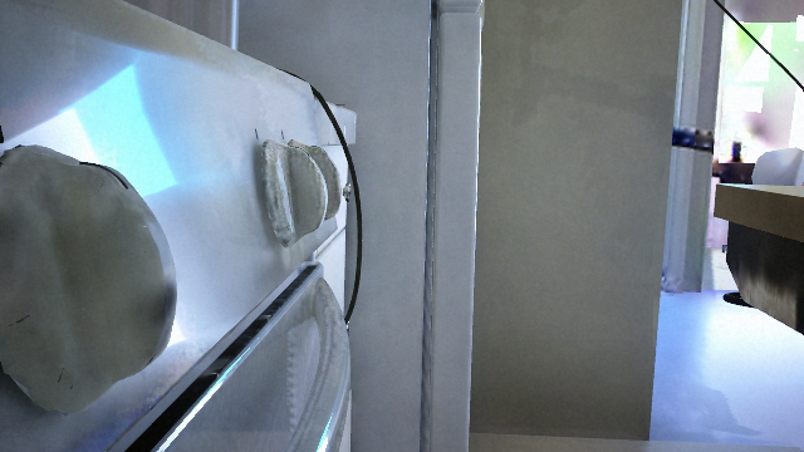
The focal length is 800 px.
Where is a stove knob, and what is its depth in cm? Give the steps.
Location: (283, 186)
Opposite edges: (286, 144), (304, 234)
Apparent size = sqrt((304 - 286)^2 + (234 - 144)^2) = 92 px
Physical size: about 4.8 cm
Distance from the camera = focal length * physical size / apparent size = 800 * 4.8 / 92 = 41.7 cm
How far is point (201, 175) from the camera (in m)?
0.31
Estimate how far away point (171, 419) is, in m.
0.29
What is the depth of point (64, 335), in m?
0.16
